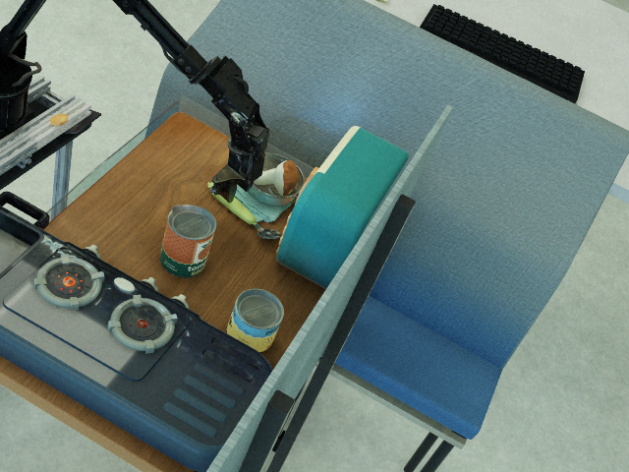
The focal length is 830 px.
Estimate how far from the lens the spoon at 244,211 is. 1.27 m
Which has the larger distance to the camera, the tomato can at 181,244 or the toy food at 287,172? The toy food
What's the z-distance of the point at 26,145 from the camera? 1.26 m
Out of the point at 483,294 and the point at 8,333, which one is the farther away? The point at 483,294
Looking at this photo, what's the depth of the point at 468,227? 1.41 m
